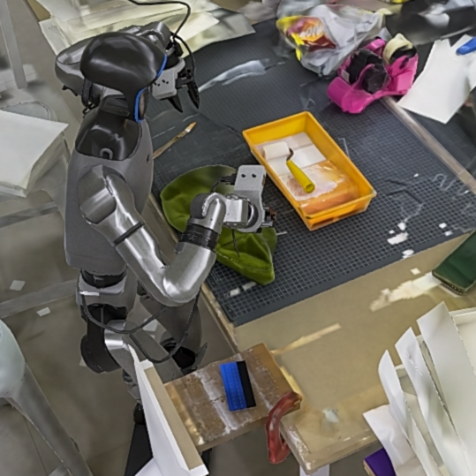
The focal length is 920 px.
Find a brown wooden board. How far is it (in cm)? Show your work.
Position in the image: (214, 421)
Edges: (181, 419), (283, 373)
Span in the image = sqrt((283 - 181)**2 + (419 - 373)**2) = 112 px
True span ~ 19.2 cm
Depth = focal length * true span / span in the image = 920 * 19.2 / 112 = 157.7 cm
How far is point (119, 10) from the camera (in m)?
2.202
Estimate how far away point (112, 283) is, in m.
1.839
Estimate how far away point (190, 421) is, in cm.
152.3
